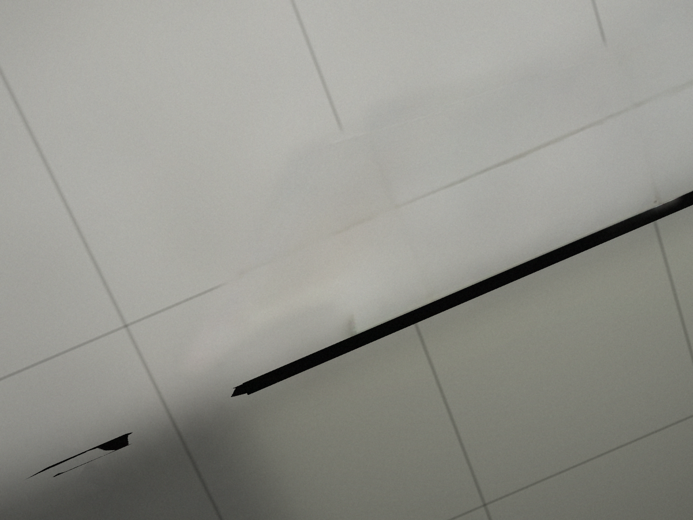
The photo places the point at [181, 64] at a depth of 2.85 m.
The photo places the point at [654, 378] at a depth of 3.38 m.
The photo places the point at [4, 122] at a depth of 2.83 m.
The photo places the point at [1, 102] at a depth of 2.81 m.
